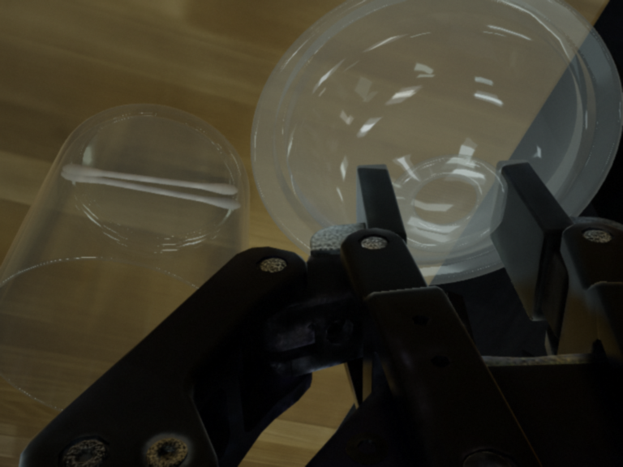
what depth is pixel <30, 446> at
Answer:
Roughly 3.2 inches.
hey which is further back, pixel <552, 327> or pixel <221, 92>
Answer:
Pixel <221, 92> is farther.
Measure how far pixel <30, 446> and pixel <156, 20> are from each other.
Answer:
Estimated: 8.1 inches.
